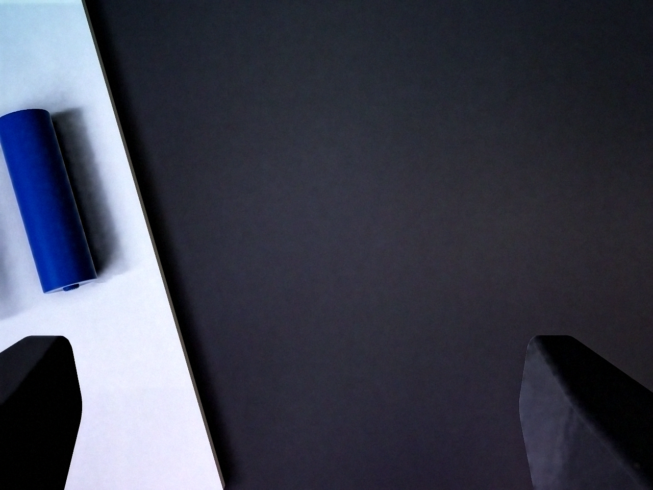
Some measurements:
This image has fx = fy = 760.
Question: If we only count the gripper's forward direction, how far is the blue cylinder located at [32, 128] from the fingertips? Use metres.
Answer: 0.133 metres

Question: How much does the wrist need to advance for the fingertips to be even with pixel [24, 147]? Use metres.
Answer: 0.129 metres

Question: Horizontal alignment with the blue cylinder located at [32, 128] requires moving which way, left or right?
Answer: left

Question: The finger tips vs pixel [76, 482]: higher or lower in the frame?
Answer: higher

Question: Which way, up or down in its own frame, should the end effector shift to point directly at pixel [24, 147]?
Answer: down

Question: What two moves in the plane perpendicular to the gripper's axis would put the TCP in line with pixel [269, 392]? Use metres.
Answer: 0.014 metres to the left, 0.095 metres down

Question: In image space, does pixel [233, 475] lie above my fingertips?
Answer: no

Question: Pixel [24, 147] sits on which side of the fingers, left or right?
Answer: left

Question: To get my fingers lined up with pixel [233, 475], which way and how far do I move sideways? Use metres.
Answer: 0.025 metres to the left

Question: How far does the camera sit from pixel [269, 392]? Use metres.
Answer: 0.226 metres

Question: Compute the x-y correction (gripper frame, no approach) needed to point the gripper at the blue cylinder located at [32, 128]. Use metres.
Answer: 0.077 metres to the left, 0.019 metres down

